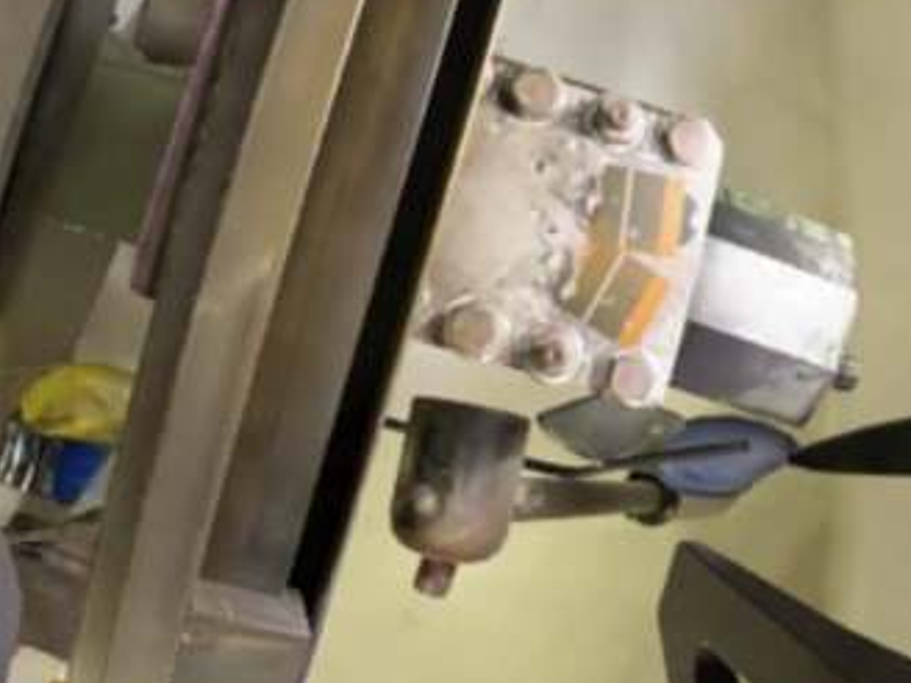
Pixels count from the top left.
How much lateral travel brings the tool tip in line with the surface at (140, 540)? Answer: left: 3 centimeters
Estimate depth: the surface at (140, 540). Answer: around 14 centimeters
